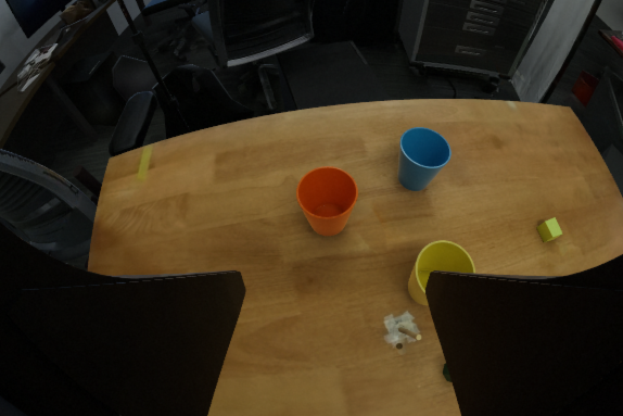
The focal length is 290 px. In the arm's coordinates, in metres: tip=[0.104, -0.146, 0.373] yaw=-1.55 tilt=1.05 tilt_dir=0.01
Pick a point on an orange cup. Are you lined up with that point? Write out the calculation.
Orange cup: pixel (316, 198)
Spot straight below the gripper: (334, 330)
Offset right in the image ~ -0.026 m
Offset up in the image ~ 0.185 m
Image right, in the arm's axes = (cos(yaw), sin(yaw)) = (cos(-1.55), sin(-1.55)) = (0.021, -1.000)
Image up, in the arm's axes = (-sin(yaw), cos(yaw)) = (1.000, 0.021)
Move = offset right * image right + offset up * image up = -0.026 * (0.021, -1.000) + 0.185 * (1.000, 0.021) = (0.184, 0.030) m
Goal = tip + move = (0.104, -0.146) + (0.184, 0.030) = (0.288, -0.116) m
Length of the move = sqrt(0.184**2 + 0.030**2) = 0.186 m
Lined up (within 0.02 m)? 0.186 >= 0.02, so no
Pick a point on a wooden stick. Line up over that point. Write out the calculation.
Wooden stick: pixel (396, 326)
Spot straight below the gripper: (334, 330)
Offset right in the image ~ 0.084 m
Offset up in the image ~ 0.004 m
Image right, in the arm's axes = (cos(yaw), sin(yaw)) = (cos(-1.55), sin(-1.55)) = (0.021, -1.000)
Image up, in the arm's axes = (-sin(yaw), cos(yaw)) = (1.000, 0.021)
Move = offset right * image right + offset up * image up = 0.084 * (0.021, -1.000) + 0.004 * (1.000, 0.021) = (0.006, -0.084) m
Goal = tip + move = (0.104, -0.146) + (0.006, -0.084) = (0.110, -0.230) m
Length of the move = sqrt(0.006**2 + (-0.084)**2) = 0.084 m
Lined up before moving (within 0.02 m)? 0.084 >= 0.02, so no
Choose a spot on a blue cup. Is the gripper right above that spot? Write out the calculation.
Blue cup: pixel (416, 173)
Spot straight below the gripper: (334, 330)
Offset right in the image ~ 0.117 m
Offset up in the image ~ 0.209 m
Image right, in the arm's axes = (cos(yaw), sin(yaw)) = (cos(-1.55), sin(-1.55)) = (0.021, -1.000)
Image up, in the arm's axes = (-sin(yaw), cos(yaw)) = (1.000, 0.021)
Move = offset right * image right + offset up * image up = 0.117 * (0.021, -1.000) + 0.209 * (1.000, 0.021) = (0.211, -0.113) m
Goal = tip + move = (0.104, -0.146) + (0.211, -0.113) = (0.315, -0.259) m
Length of the move = sqrt(0.211**2 + (-0.113)**2) = 0.239 m
Lined up (within 0.02 m)? 0.239 >= 0.02, so no
